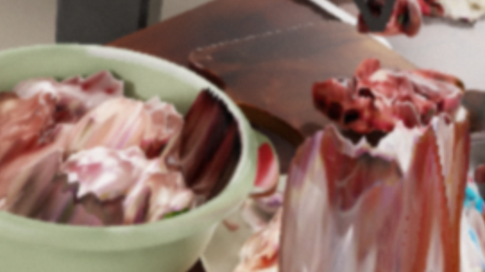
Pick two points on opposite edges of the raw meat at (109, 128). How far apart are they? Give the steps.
Physical size ~ 11.0 cm
Edge pixels: (53, 131), (182, 126)
Size in the image = sqrt((182 - 53)**2 + (131 - 126)**2) = 129 px
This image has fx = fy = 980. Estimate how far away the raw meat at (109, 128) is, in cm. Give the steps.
Distance from the camera = focal length * physical size / size in the image = 980 * 11.0 / 129 = 83.6 cm
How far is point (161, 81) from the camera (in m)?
0.92
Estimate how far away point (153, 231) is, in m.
0.71
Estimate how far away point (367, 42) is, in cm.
123.5
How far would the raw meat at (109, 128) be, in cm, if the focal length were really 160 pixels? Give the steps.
Distance from the camera = focal length * physical size / size in the image = 160 * 11.0 / 129 = 13.6 cm
